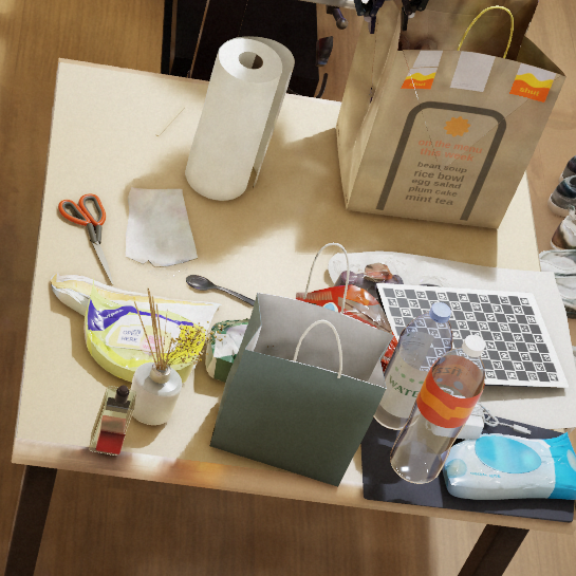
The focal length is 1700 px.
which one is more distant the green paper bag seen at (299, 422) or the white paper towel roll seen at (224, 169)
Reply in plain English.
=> The white paper towel roll, I'd say.
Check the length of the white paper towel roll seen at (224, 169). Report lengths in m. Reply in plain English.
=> close to 0.30 m
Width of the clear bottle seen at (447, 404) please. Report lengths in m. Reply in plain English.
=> About 0.08 m, judging by the image.
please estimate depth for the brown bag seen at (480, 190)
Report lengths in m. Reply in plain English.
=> 3.00 m.
